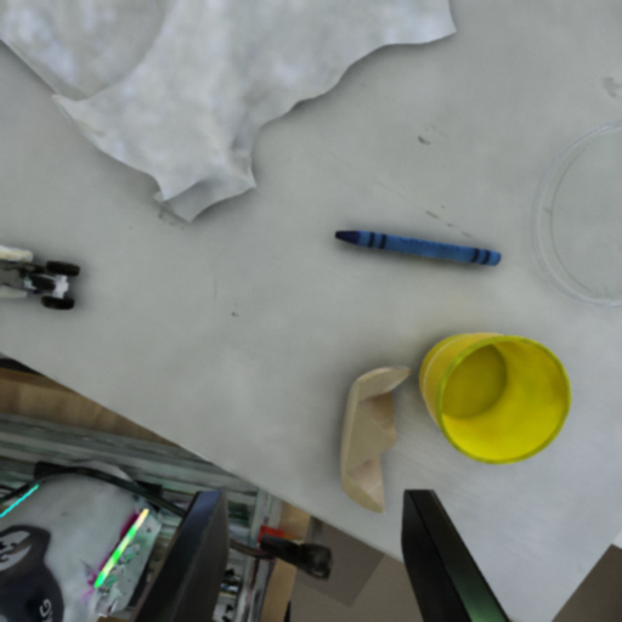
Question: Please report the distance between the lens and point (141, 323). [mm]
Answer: The camera is separated from point (141, 323) by 142 millimeters.

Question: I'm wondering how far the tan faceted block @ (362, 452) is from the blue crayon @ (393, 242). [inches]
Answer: The real-world distance between the blue crayon @ (393, 242) and the tan faceted block @ (362, 452) is approximately 4.1 inches.

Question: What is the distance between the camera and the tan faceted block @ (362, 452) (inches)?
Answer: From the viewpoint of this photo, the tan faceted block @ (362, 452) is 4.9 inches away.

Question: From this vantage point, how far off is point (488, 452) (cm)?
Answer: Point (488, 452) is at a depth of 11.8 centimeters.

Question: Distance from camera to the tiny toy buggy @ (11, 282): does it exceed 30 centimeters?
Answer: no

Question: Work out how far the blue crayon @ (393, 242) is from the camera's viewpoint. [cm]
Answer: From the viewpoint of this photo, the blue crayon @ (393, 242) is 12.9 centimeters away.

